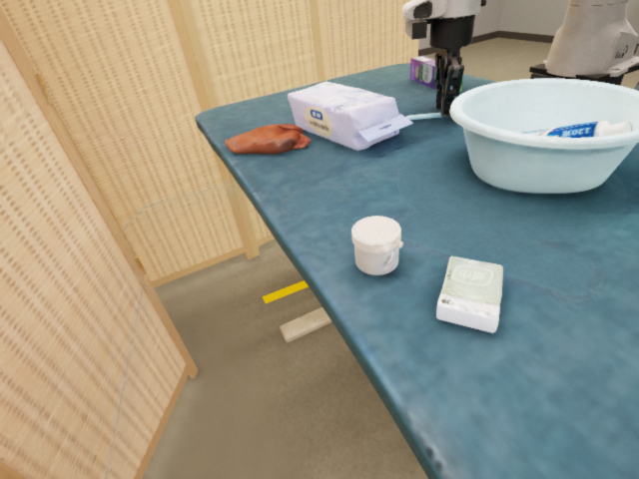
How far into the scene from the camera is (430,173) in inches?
22.52

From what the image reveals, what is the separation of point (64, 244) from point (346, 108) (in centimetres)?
62.5

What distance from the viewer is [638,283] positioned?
35.2 centimetres

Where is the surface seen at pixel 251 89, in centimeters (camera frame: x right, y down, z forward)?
(-25.7, -56.4, 135.9)

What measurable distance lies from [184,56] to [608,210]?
1226 millimetres

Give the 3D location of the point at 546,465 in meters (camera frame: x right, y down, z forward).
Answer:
(0.151, 0.151, 0.241)

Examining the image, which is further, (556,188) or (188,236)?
(188,236)

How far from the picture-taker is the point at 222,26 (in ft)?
3.961

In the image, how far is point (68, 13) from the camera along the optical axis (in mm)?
1013

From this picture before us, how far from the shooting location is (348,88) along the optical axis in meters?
0.743

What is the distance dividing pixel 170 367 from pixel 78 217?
548mm

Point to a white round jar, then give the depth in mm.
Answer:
(374, 268), 394 mm

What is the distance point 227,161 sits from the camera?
707 millimetres

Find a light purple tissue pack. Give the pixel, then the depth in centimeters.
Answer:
(368, 119), 64.3 centimeters

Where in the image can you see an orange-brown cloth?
[246,142]

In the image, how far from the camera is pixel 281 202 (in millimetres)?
554

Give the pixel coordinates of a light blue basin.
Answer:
(572, 164)

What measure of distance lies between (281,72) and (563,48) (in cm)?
92.8

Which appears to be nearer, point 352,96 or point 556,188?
point 556,188

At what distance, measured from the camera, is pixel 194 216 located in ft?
4.868

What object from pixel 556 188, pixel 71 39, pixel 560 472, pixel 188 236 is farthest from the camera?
pixel 188 236
